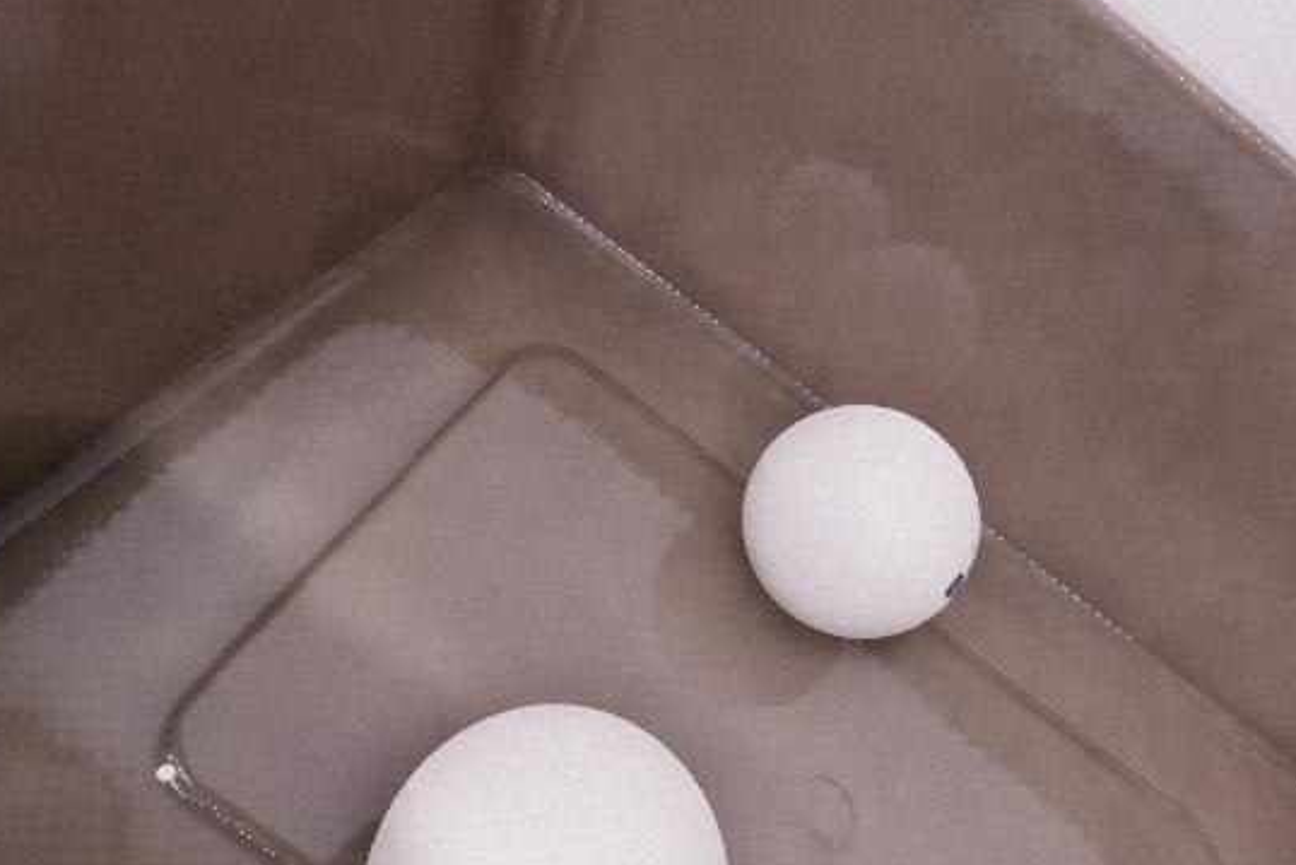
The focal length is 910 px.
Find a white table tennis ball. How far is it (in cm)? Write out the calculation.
Location: (897, 514)
Opposite edges: (778, 438), (944, 604)
Span in the image = sqrt((944 - 778)**2 + (604 - 438)**2) = 235 px
Physical span ~ 3.8 cm
Depth = focal length * physical span / span in the image = 910 * 3.8 / 235 = 14.7 cm
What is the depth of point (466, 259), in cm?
17.9
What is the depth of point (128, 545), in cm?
12.2
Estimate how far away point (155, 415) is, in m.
0.133
